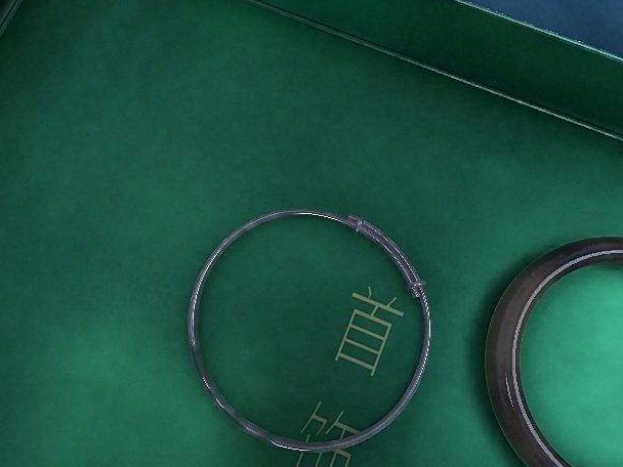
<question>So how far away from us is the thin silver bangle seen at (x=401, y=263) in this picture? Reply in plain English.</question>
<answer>The distance between the lens and the thin silver bangle seen at (x=401, y=263) is 16.0 cm.</answer>
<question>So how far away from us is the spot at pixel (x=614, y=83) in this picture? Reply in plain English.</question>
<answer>The distance between the lens and the spot at pixel (x=614, y=83) is 15.2 cm.</answer>
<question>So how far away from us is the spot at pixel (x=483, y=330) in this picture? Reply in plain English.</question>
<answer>The distance between the lens and the spot at pixel (x=483, y=330) is 16.0 cm.</answer>
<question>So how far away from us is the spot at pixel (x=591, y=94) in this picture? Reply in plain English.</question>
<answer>The distance between the lens and the spot at pixel (x=591, y=94) is 16.1 cm.</answer>
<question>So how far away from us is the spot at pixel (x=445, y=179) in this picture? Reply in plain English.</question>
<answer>The distance between the lens and the spot at pixel (x=445, y=179) is 16.9 cm.</answer>
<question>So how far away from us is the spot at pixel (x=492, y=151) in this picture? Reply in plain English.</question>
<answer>The distance between the lens and the spot at pixel (x=492, y=151) is 17.1 cm.</answer>
